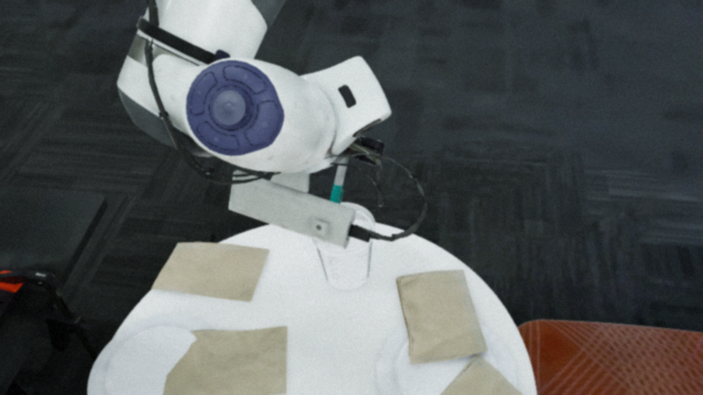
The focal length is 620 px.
The true width of the brown napkin near (434, 322) is 10.3cm.
